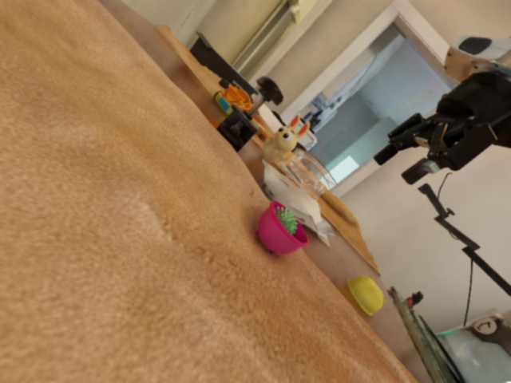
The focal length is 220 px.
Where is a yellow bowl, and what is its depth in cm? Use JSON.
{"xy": [374, 298], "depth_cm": 33.6}
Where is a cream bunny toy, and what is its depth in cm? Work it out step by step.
Location: (287, 138)
Edges: (276, 131), (294, 148)
Apparent size = √((294 - 276)² + (148 - 131)²) = 25 px
Physical size ≈ 5.6 cm
Depth = focal length × physical size / apparent size = 220 × 5.6 / 25 = 49.3 cm
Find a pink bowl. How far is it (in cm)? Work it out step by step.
Location: (267, 234)
Edges: (264, 210), (294, 251)
Apparent size = √((294 - 264)² + (251 - 210)²) = 51 px
Physical size ≈ 5.2 cm
Depth = focal length × physical size / apparent size = 220 × 5.2 / 51 = 22.4 cm
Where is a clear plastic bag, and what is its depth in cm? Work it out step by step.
Location: (308, 175)
Edges: (291, 156), (325, 190)
Apparent size = √((325 - 291)² + (190 - 156)²) = 48 px
Physical size ≈ 12.9 cm
Depth = focal length × physical size / apparent size = 220 × 12.9 / 48 = 59.1 cm
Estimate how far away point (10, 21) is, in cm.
17.3
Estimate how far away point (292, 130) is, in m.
0.501
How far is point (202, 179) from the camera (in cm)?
22.2
